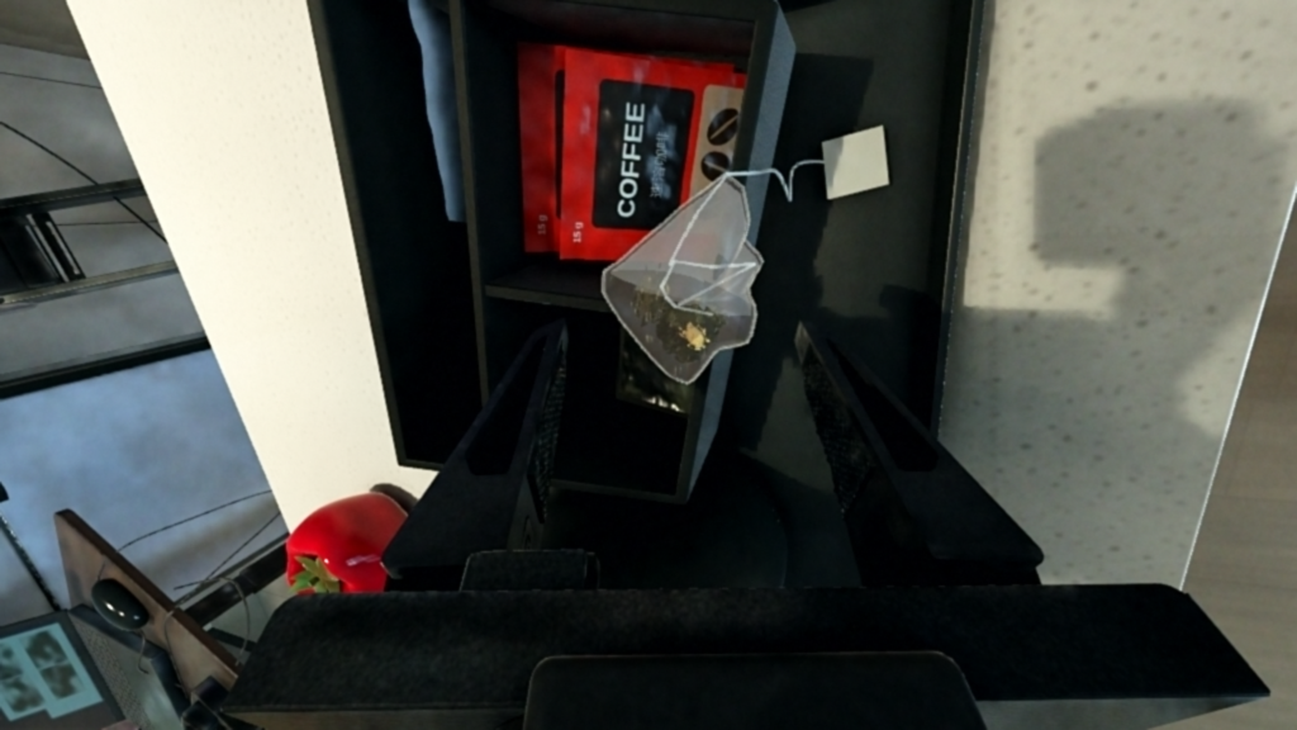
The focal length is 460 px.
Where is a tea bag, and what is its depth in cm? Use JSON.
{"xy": [654, 298], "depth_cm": 12.1}
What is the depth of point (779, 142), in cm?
18.0
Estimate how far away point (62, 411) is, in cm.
101.0
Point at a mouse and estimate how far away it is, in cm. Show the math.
Location: (120, 600)
Endpoints: (95, 583), (141, 628)
Apparent size = sqrt((141 - 95)^2 + (628 - 583)^2) = 64 px
True size: about 10.7 cm
Depth = focal length * true size / apparent size = 460 * 10.7 / 64 = 76.9 cm
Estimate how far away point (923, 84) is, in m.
0.159
